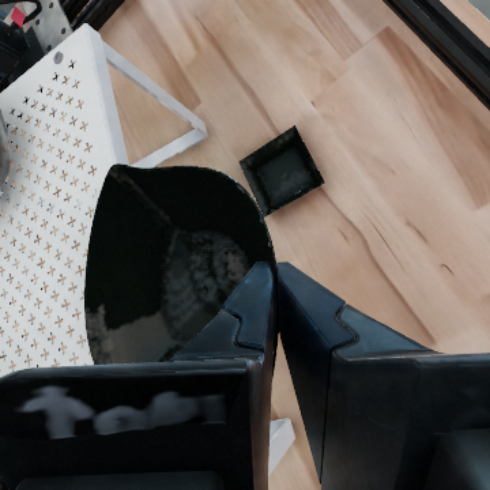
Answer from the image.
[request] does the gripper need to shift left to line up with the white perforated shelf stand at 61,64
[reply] Yes
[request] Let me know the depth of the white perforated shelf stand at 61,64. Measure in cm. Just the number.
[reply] 23.0
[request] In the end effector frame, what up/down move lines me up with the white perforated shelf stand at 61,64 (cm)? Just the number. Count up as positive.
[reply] 7.1
